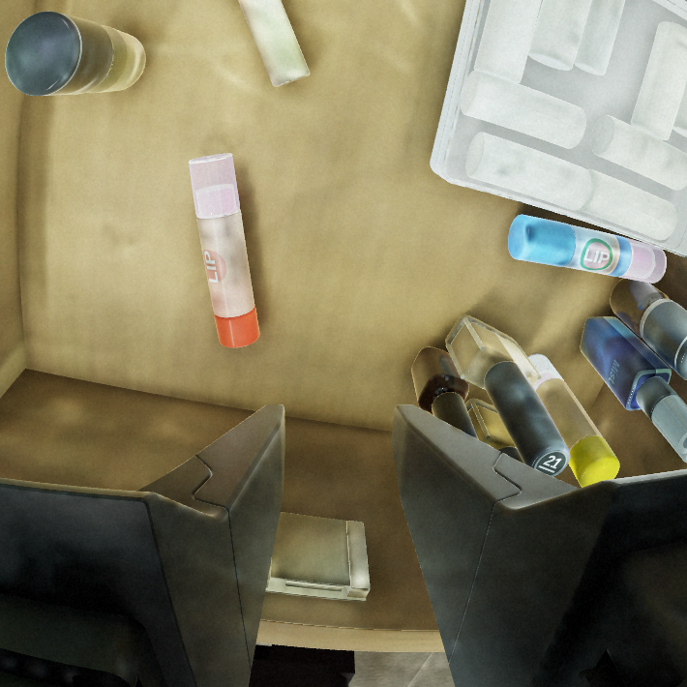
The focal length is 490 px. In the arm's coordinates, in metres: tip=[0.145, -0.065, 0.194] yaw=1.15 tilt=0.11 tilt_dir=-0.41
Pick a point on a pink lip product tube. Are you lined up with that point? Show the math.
Pink lip product tube: pixel (224, 269)
Where the gripper would land: (326, 292)
Offset right in the image ≈ -0.037 m
Offset up in the image ≈ 0.014 m
Image right, in the arm's axes = (cos(yaw), sin(yaw)) = (cos(1.15), sin(1.15)) = (0.408, 0.913)
Image up, in the arm's axes = (-sin(yaw), cos(yaw)) = (-0.913, 0.408)
Move = offset right × image right + offset up × image up = -0.037 × (0.408, 0.913) + 0.014 × (-0.913, 0.408) = (-0.028, -0.028) m
Target = tip + move = (0.145, -0.065) + (-0.028, -0.028) = (0.117, -0.093) m
Length of the move = √((-0.028)² + (-0.028)²) = 0.040 m
Lined up (within 0.02 m)? 0.040 ≥ 0.02, so no
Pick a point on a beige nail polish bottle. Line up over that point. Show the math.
Beige nail polish bottle: pixel (480, 350)
Where the gripper would land: (326, 292)
Offset right in the image ≈ 0.058 m
Offset up in the image ≈ -0.011 m
Image right, in the arm's axes = (cos(yaw), sin(yaw)) = (cos(1.15), sin(1.15)) = (0.408, 0.913)
Image up, in the arm's axes = (-sin(yaw), cos(yaw)) = (-0.913, 0.408)
Move = offset right × image right + offset up × image up = 0.058 × (0.408, 0.913) + (-0.011) × (-0.913, 0.408) = (0.034, 0.048) m
Target = tip + move = (0.145, -0.065) + (0.034, 0.048) = (0.179, -0.017) m
Length of the move = √(0.034² + 0.048²) = 0.059 m
Already lined up (within 0.02 m)? 0.059 ≥ 0.02, so no
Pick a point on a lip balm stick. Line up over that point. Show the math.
Lip balm stick: pixel (556, 249)
Where the gripper would land: (326, 292)
Offset right in the image ≈ 0.086 m
Offset up in the image ≈ 0.028 m
Image right, in the arm's axes = (cos(yaw), sin(yaw)) = (cos(1.15), sin(1.15)) = (0.408, 0.913)
Image up, in the arm's axes = (-sin(yaw), cos(yaw)) = (-0.913, 0.408)
Move = offset right × image right + offset up × image up = 0.086 × (0.408, 0.913) + 0.028 × (-0.913, 0.408) = (0.010, 0.090) m
Target = tip + move = (0.145, -0.065) + (0.010, 0.090) = (0.155, 0.025) m
Length of the move = √(0.010² + 0.090²) = 0.091 m
Already lined up (within 0.02 m)? 0.091 ≥ 0.02, so no
